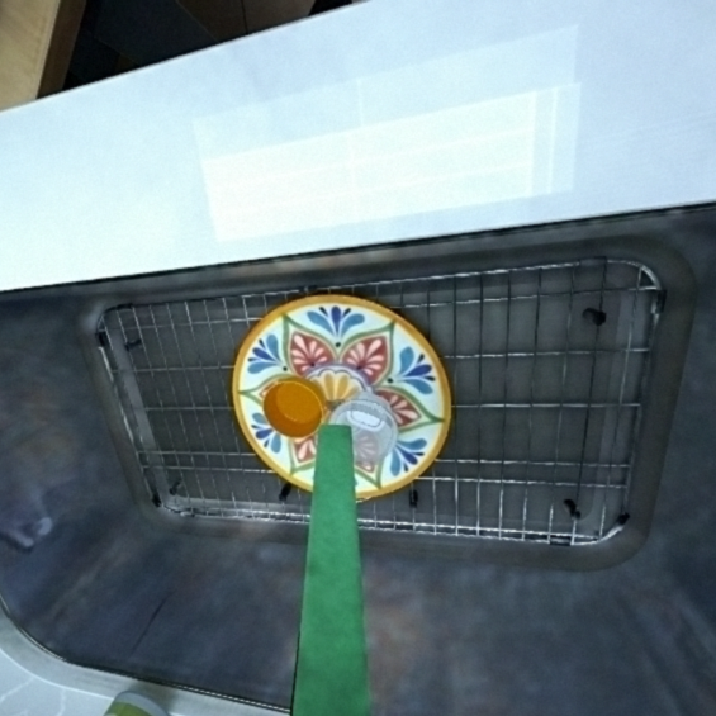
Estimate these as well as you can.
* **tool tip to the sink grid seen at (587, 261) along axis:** 24.2 cm
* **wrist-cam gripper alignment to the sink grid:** right 24.2 cm; up 16.4 cm
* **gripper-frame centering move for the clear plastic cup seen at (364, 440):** right 4.2 cm; down 2.7 cm
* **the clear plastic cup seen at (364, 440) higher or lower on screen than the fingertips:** higher
